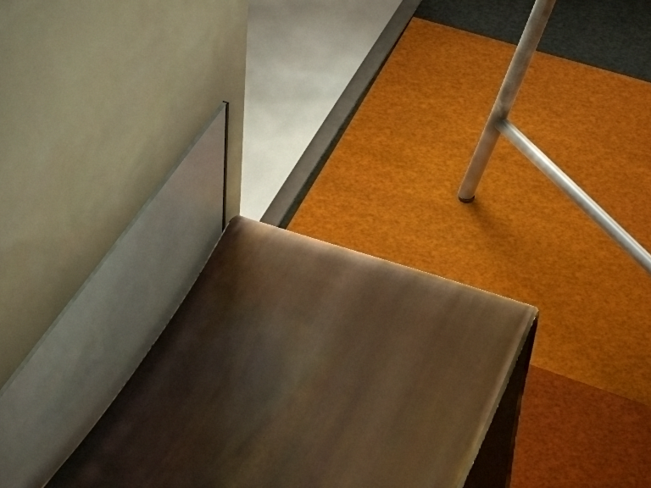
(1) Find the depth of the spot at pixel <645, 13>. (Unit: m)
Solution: 2.80 m.
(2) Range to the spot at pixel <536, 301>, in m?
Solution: 2.35 m.
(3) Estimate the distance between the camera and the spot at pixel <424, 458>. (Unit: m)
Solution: 1.67 m.
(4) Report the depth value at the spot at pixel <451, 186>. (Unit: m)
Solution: 2.50 m.
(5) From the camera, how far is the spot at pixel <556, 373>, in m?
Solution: 2.26 m.
